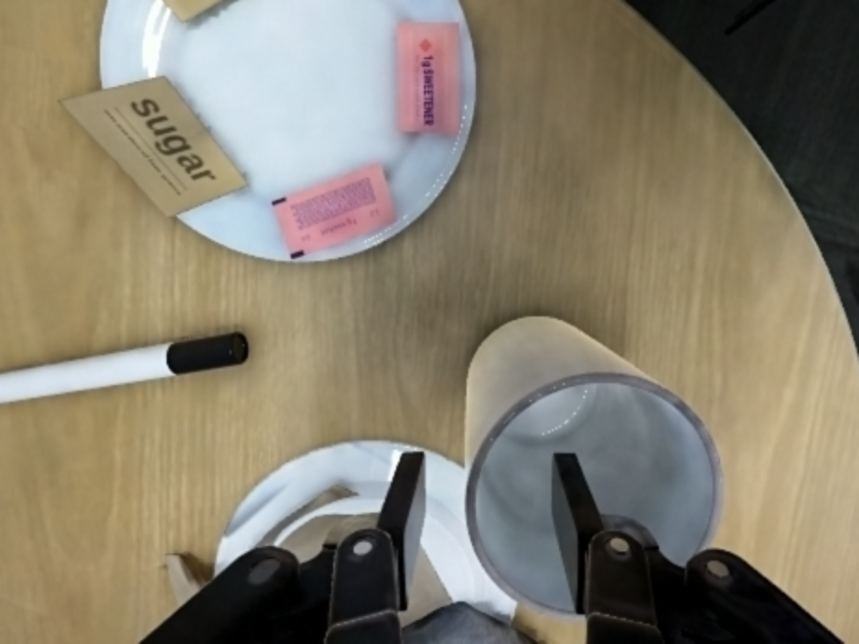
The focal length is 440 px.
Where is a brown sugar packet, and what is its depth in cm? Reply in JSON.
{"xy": [163, 137], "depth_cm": 22.9}
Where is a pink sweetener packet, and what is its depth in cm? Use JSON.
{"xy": [428, 99], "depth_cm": 23.4}
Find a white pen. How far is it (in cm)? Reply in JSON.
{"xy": [37, 376], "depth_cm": 23.6}
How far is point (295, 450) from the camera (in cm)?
26.7
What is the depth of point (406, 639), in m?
0.262
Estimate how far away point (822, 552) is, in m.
0.299
